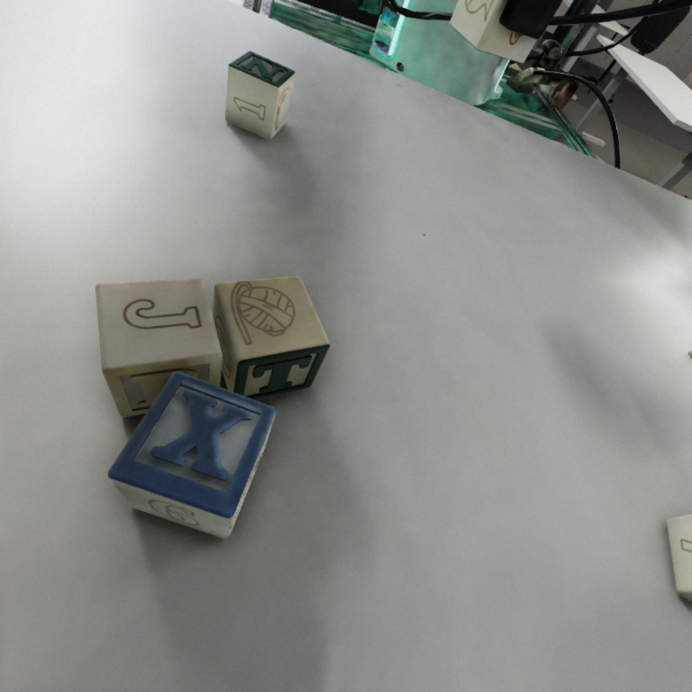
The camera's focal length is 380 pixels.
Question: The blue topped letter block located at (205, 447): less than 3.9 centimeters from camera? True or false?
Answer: false

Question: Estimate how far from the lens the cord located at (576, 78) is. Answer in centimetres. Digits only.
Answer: 52.5

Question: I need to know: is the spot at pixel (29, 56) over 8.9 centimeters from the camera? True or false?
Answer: true

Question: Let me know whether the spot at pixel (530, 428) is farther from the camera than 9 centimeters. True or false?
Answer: true

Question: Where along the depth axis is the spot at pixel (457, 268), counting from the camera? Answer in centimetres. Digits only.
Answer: 21.9

